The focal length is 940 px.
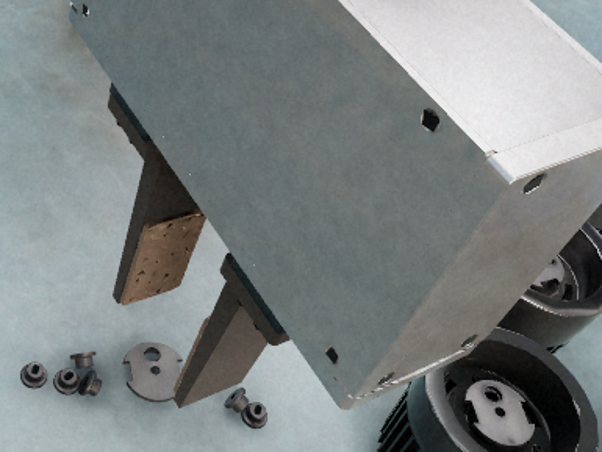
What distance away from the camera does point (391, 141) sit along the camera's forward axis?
0.188 metres

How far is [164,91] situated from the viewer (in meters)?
0.250

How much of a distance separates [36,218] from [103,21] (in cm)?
13.6

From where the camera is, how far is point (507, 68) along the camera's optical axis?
190 mm

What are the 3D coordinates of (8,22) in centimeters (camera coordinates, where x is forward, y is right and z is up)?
(44.8, -14.5, 10.1)

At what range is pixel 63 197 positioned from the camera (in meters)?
0.390

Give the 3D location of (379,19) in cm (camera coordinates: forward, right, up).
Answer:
(18.8, 1.5, 4.0)

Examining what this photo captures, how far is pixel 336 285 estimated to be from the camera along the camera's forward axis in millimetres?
215

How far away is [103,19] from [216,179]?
0.064 metres

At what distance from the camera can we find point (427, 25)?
19.1cm

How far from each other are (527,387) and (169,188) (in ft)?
0.493

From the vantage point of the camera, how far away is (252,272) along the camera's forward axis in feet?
0.791

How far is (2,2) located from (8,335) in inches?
7.78

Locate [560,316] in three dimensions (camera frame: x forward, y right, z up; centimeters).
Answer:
(36.9, 9.1, -3.2)

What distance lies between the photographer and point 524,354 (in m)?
0.351

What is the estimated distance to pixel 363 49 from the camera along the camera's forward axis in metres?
0.187
